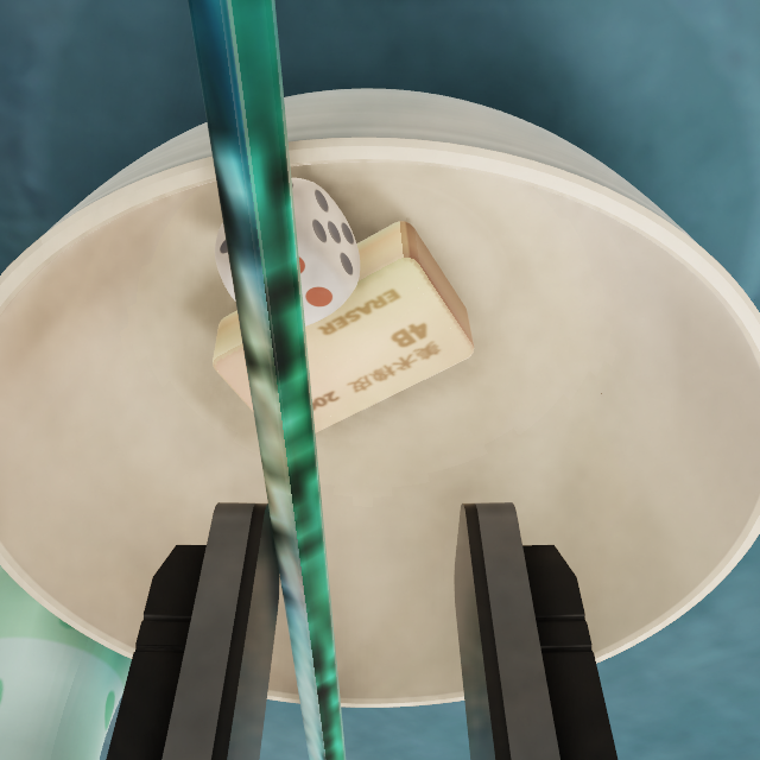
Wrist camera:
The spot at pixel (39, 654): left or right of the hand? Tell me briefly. Left for the spot at pixel (39, 654).
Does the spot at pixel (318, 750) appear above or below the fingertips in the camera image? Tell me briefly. The spot at pixel (318, 750) appears below the fingertips in the camera image.
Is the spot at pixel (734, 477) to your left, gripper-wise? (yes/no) no
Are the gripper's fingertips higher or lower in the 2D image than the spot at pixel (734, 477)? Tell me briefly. In the 2D image, the gripper's fingertips appear lower than the spot at pixel (734, 477).
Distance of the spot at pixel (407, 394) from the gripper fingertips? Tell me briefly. 6.6 centimeters away.
